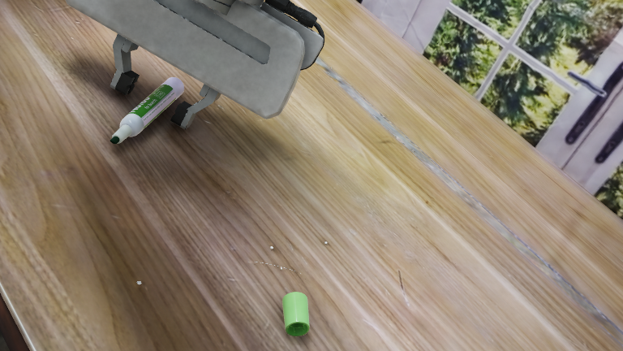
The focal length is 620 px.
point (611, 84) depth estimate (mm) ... 806
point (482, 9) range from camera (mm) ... 911
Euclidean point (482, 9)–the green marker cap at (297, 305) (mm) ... 658
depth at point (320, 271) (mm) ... 467
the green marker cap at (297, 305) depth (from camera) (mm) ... 405
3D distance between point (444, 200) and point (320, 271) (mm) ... 225
